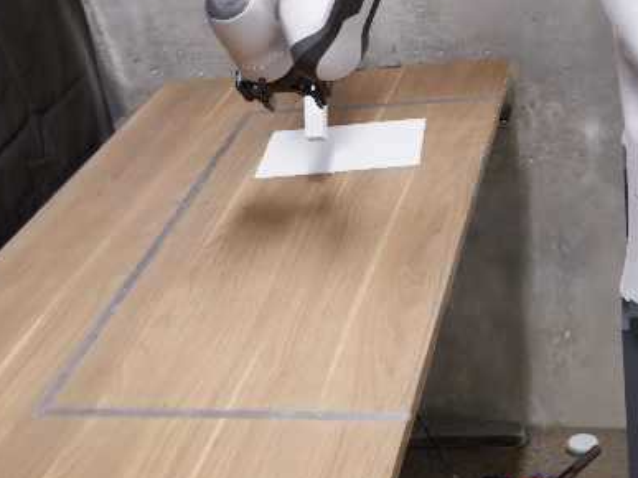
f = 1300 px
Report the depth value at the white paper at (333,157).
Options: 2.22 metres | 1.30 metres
2.22 metres
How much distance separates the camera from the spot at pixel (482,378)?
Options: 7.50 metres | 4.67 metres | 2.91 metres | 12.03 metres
2.91 metres
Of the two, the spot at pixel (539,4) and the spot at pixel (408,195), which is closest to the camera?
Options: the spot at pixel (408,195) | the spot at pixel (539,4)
the spot at pixel (408,195)
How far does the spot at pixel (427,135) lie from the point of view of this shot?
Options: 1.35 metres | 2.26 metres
2.26 metres
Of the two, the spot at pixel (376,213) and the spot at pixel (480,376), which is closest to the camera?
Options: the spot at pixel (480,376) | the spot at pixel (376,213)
the spot at pixel (376,213)
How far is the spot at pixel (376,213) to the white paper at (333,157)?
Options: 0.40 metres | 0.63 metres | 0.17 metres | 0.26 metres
0.26 metres
